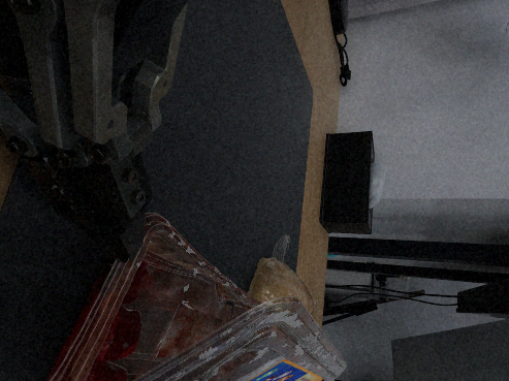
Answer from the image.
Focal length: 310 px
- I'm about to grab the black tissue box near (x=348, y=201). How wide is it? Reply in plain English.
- The real-world width of the black tissue box near (x=348, y=201) is close to 138 mm.
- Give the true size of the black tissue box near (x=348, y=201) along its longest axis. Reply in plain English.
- The physical length of the black tissue box near (x=348, y=201) comes to roughly 215 mm.
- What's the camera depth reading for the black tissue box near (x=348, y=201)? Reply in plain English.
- The scene depth at the black tissue box near (x=348, y=201) is 624 mm.
